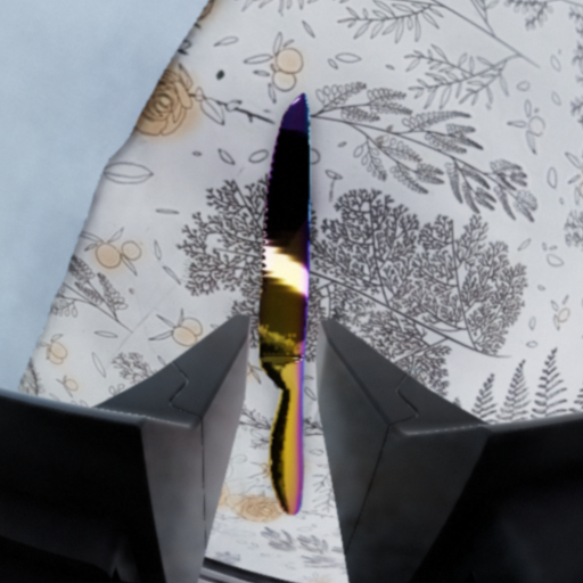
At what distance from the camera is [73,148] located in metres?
0.15

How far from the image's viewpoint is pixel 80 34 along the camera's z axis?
0.13 metres

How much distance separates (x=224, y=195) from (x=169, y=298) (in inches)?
2.01

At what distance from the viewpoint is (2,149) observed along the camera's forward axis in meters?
0.15

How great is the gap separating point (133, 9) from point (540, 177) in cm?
17.9

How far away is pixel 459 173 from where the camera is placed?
0.532 feet

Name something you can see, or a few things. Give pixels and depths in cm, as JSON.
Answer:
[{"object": "shiny gold purple utensil", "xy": [292, 267], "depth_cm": 17.2}]

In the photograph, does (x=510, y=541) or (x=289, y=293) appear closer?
(x=510, y=541)

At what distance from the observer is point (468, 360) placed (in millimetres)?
198

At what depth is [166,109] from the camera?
0.487 feet

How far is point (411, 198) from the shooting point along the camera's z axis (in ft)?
0.54

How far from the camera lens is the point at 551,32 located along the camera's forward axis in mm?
138

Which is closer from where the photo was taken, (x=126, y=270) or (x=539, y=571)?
(x=539, y=571)

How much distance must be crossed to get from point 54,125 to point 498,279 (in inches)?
7.86

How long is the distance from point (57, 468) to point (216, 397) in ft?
0.10

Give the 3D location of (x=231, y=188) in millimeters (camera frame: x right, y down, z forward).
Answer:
(-23, -39, 162)

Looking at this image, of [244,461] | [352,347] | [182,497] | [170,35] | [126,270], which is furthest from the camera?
[244,461]

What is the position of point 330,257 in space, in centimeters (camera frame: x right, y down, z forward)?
(1.6, -1.3, 17.4)
